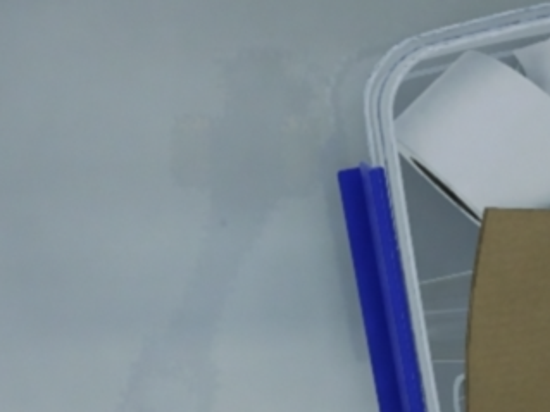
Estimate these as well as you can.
Operator: The spot at pixel 409,252 or the spot at pixel 364,81, which one's closer?
Robot: spot at pixel 409,252
Operator: What's the spatial distance between the white roll @ 469,133 and the spot at pixel 409,252? (in mm) Just the number.
Robot: 45
Operator: Roughly how far is the spot at pixel 223,162 from the spot at pixel 131,57 in the actual scene? (in mm) Just the number.
Robot: 62
Operator: Depth of the spot at pixel 242,193 from the viewer? (in mm) Just the number.
Robot: 318
Operator: Give me the range from the camera to the white roll @ 469,133. (in mm) Just the number.
Robot: 255
Operator: Given 200 millimetres, is the spot at pixel 131,57 nearer the camera than that? Answer yes or no.
Robot: No
Operator: Is the gap between the camera and the spot at pixel 352,295 smaller than 240 millimetres? Answer yes or no.
Robot: No
